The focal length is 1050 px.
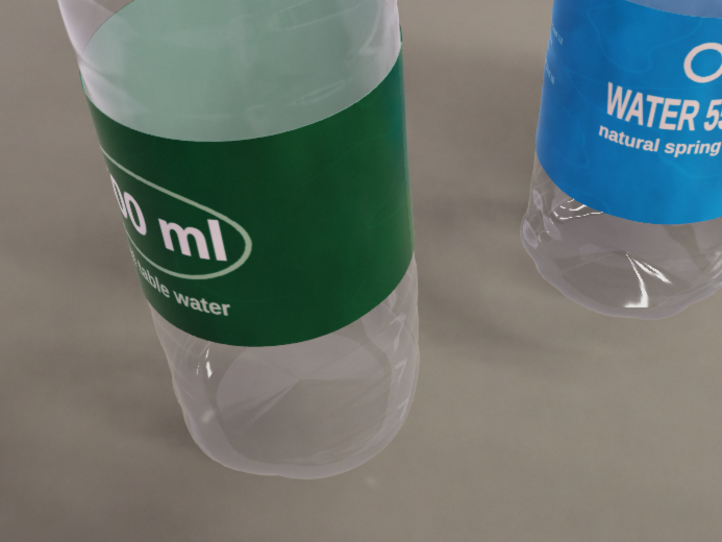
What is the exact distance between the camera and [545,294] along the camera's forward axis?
32.3 centimetres

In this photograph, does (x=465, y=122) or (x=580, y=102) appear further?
(x=465, y=122)

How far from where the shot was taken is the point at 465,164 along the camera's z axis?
1.210 feet

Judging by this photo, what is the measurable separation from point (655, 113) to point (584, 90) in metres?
0.02

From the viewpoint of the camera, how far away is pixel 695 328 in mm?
312

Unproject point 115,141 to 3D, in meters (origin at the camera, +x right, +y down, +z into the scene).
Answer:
(-0.045, -0.024, 0.196)

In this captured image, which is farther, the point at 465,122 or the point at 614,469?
the point at 465,122

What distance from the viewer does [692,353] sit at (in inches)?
12.03

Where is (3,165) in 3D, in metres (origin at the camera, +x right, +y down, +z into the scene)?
(-0.124, -0.037, 0.370)

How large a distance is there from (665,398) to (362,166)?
13.9cm

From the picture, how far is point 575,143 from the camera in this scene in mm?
274

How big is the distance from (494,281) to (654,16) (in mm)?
113

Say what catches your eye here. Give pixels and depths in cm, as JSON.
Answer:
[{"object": "clear bottle", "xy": [652, 30], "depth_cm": 23.9}]

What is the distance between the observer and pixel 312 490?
27.5 centimetres

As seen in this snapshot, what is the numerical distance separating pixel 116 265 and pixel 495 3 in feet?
0.68

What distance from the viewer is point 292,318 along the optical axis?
8.49 inches

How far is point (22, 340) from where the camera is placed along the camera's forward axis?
12.31 inches
